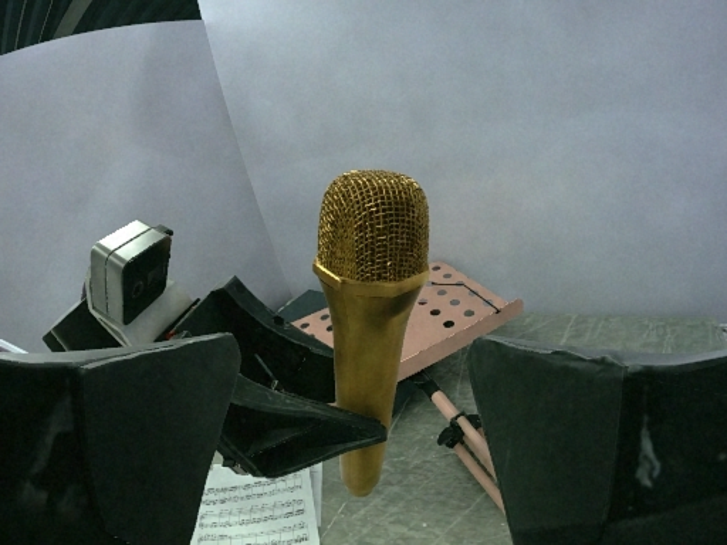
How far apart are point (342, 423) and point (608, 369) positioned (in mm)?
146

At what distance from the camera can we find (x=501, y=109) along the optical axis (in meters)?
0.513

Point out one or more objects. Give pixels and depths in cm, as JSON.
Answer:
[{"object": "gold microphone", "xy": [359, 244], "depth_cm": 11.8}, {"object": "sheet music page", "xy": [317, 484], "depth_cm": 43.1}]

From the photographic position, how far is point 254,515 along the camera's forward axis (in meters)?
0.391

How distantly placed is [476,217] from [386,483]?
507 millimetres

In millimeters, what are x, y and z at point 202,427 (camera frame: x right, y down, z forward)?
(-40, 38, 71)

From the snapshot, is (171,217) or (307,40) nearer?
(307,40)

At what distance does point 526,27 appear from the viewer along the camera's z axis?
0.412m

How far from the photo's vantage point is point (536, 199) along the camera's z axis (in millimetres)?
561

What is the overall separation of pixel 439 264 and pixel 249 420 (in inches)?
23.76

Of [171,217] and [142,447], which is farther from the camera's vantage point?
[171,217]

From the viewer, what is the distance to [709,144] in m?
0.320

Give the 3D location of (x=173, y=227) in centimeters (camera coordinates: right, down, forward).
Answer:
(-44.8, -10.6, 70.8)

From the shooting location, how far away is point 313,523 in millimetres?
369

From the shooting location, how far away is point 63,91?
0.428 m

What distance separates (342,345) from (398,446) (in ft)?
1.300

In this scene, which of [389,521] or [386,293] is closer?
[386,293]

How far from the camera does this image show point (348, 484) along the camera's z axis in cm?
21.5
